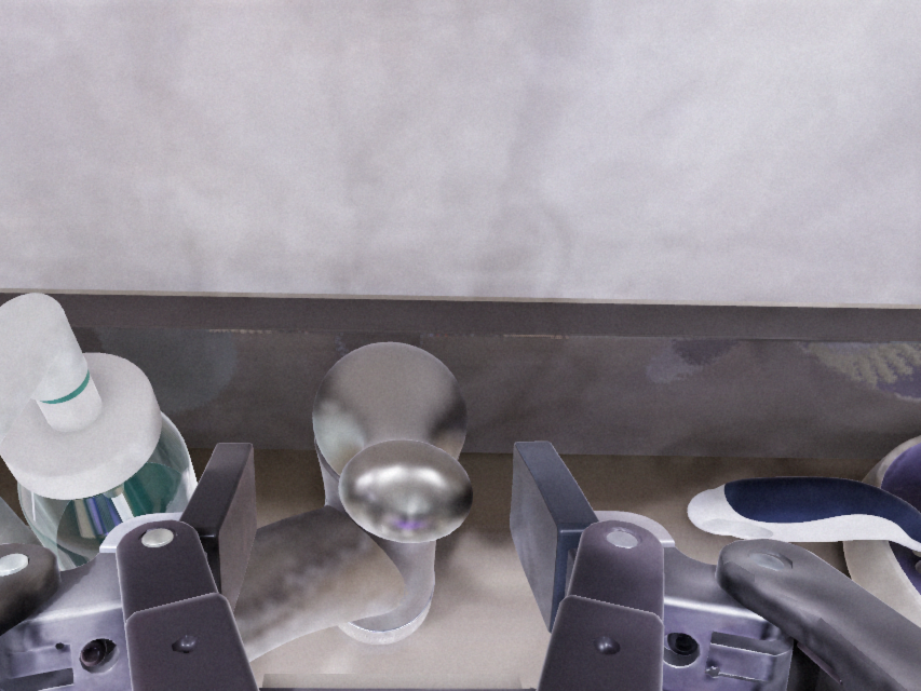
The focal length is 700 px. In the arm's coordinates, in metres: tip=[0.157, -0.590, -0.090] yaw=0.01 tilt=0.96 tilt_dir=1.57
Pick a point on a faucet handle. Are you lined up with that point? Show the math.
Faucet handle: at (369, 438)
Where the gripper would land if lowered straight down: (381, 492)
Offset right in the picture ≈ -0.003 m
Offset up in the picture ≈ 0.012 m
Picture right, in the arm's axes = (cos(yaw), sin(yaw)) = (cos(0.01), sin(0.01)) = (1.000, 0.010)
Picture up, in the arm's axes = (-sin(yaw), cos(yaw)) = (-0.010, 1.000)
Move = offset right × picture right + offset up × picture up = -0.003 × (1.000, 0.010) + 0.012 × (-0.010, 1.000) = (-0.003, 0.012) m
Target = tip + move = (0.157, -0.590) + (-0.003, 0.012) = (0.154, -0.578) m
Length of the move = √((-0.003)² + 0.012²) = 0.012 m
Lined up (within 0.02 m)? 0.012 < 0.02, so yes
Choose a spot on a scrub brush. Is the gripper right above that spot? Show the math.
Scrub brush: at (848, 512)
Where the gripper would land if lowered straight down: (381, 492)
Offset right in the picture ≈ 0.205 m
Offset up in the picture ≈ 0.061 m, ignoring height (the point only appears below the landing spot because of the viewpoint)
Picture right, in the arm's axes = (cos(yaw), sin(yaw)) = (cos(0.01), sin(0.01)) = (1.000, 0.010)
Picture up, in the arm's axes = (-sin(yaw), cos(yaw)) = (-0.010, 1.000)
Move = offset right × picture right + offset up × picture up = 0.205 × (1.000, 0.010) + 0.061 × (-0.010, 1.000) = (0.204, 0.063) m
Target = tip + move = (0.157, -0.590) + (0.204, 0.063) = (0.361, -0.527) m
Length of the move = √(0.204² + 0.063²) = 0.214 m
Lined up (within 0.02 m)? 0.214 ≥ 0.02, so no
